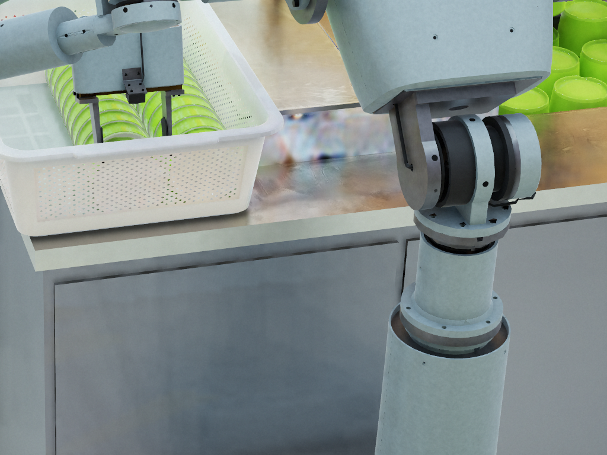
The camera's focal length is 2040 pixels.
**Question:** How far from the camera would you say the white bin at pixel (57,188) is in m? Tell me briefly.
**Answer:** Depth: 2.87 m.

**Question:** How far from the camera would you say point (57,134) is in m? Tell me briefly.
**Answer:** Depth: 3.17 m.

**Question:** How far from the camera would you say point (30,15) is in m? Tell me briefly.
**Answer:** Depth: 2.56 m.

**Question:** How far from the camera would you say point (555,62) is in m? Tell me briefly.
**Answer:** Depth: 3.50 m.

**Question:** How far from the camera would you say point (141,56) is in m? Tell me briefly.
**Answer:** Depth: 2.84 m.

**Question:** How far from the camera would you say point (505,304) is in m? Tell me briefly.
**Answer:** Depth: 3.22 m.

